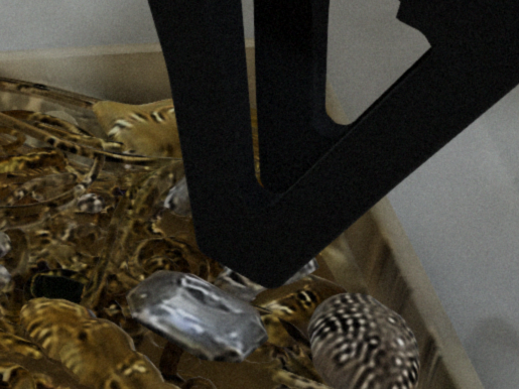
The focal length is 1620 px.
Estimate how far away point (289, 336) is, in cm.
28.3
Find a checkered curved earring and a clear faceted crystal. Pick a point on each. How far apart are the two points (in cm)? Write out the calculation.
Checkered curved earring: at (343, 325), depth ≈ 27.1 cm
Clear faceted crystal: at (195, 321), depth ≈ 27.8 cm
Offset across the image ≈ 2.4 cm
Depth offset = 27.8 − 27.1 = 0.7 cm
Straight-line distance = √(offset across the image² + depth offset²) = √(2.4² + 0.7²) = 2.5 cm
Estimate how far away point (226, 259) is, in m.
0.252
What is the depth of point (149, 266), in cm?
30.4
